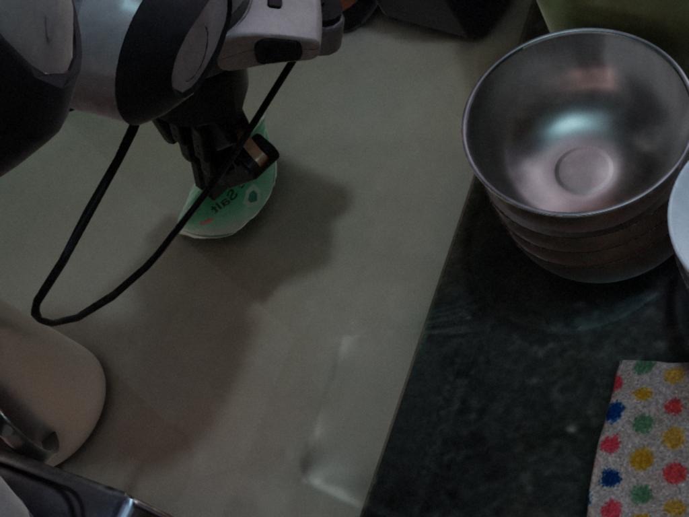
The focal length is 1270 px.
<question>Need the camera-distance difference: the spot at pixel (104, 120) minus the spot at pixel (660, 401).</question>
<answer>Roughly 414 mm.</answer>
<question>Can you measure the spot at pixel (104, 120) to the brownish-grey bowl near (665, 250)?</question>
<answer>Roughly 616 mm.</answer>
<question>Tell me the distance from the viewpoint to the brownish-grey bowl near (665, 250).</question>
<answer>Roughly 848 mm.</answer>
<question>What's the z-distance of the spot at pixel (142, 462) from the camera?</question>
<answer>Roughly 1014 mm.</answer>
<question>Find the distance between the spot at pixel (665, 223) and the camera.</question>
<answer>Roughly 827 mm.</answer>
<question>distance from camera to the spot at pixel (245, 369)?</question>
<answer>Roughly 1016 mm.</answer>
<question>From this vantage point, how far off is the spot at pixel (63, 342)?</question>
<answer>Roughly 1040 mm.</answer>
<question>How much distance separates the camera from the spot at pixel (459, 402)?</question>
<answer>Roughly 911 mm.</answer>
